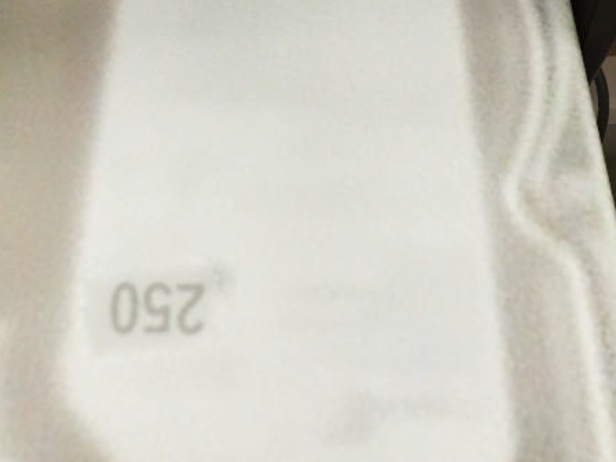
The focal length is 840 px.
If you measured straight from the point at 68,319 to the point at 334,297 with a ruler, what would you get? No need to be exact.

3 cm

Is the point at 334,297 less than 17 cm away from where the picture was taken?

yep

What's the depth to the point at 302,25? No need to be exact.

13 cm

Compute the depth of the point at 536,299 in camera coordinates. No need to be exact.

11 cm

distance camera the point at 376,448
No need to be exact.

10 cm

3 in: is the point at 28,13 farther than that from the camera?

yep

